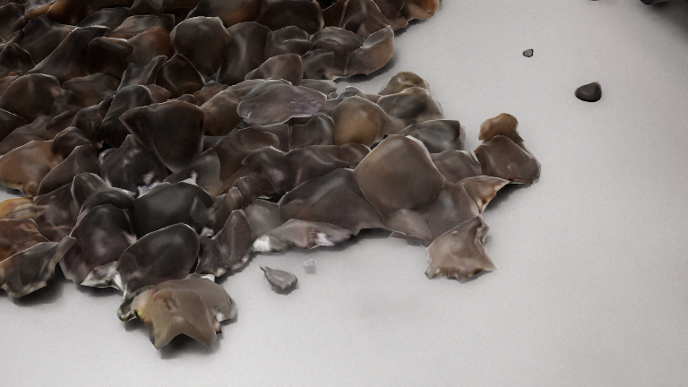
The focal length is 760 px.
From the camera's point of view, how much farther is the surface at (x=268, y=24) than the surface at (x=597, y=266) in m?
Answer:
About 0.122 meters
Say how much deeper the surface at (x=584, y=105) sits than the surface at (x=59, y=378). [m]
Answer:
About 0.104 meters
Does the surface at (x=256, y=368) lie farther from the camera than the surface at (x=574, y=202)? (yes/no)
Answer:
No
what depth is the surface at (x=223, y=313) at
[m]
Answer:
About 0.327 meters
